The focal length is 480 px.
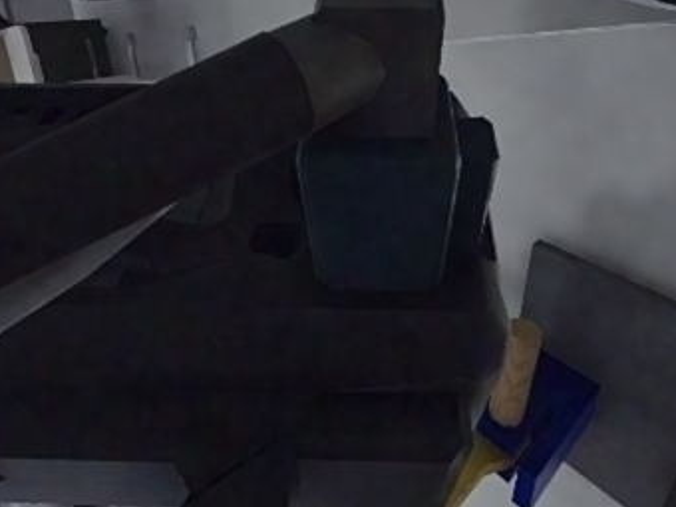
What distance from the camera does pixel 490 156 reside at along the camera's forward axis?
0.030 metres

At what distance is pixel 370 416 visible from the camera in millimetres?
41

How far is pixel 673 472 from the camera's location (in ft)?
0.882

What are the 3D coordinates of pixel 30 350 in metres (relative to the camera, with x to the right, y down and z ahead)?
(-0.023, 0.006, 0.042)

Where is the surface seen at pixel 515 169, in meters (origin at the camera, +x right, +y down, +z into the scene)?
(0.107, -0.052, 0.271)

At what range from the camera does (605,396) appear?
0.281 m

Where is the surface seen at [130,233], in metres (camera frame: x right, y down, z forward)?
(-0.011, -0.002, 0.028)

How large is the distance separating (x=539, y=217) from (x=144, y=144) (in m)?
0.285

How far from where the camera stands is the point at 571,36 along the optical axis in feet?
0.692

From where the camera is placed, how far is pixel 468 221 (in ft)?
0.115

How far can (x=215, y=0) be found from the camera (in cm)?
173.0

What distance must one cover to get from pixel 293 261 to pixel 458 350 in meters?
0.015

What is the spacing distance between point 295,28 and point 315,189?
10 mm

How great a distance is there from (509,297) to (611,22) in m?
0.721

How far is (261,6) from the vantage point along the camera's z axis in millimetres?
1520

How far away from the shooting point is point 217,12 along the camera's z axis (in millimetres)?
1751
